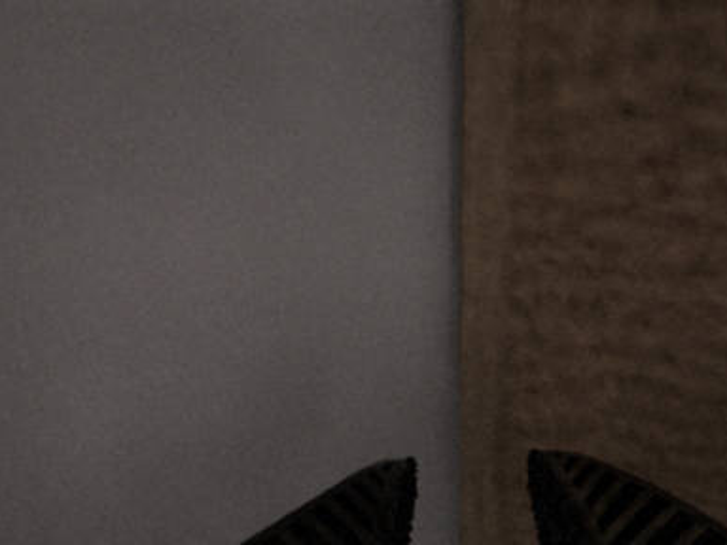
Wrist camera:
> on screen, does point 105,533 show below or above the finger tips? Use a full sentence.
In the photo, point 105,533 is below the finger tips.
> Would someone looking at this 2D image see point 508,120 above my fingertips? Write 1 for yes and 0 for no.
1.
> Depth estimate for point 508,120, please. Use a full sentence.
Judging by eye, point 508,120 is 5 inches from the camera.
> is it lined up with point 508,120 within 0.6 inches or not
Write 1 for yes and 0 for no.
0
